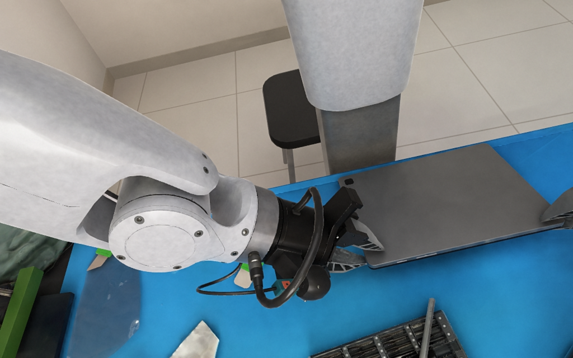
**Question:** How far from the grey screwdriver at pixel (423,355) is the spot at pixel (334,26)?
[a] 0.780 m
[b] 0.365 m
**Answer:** b

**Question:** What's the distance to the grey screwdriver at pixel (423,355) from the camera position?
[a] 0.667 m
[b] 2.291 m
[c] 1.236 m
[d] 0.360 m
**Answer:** d

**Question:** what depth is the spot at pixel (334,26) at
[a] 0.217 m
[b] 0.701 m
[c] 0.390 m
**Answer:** c

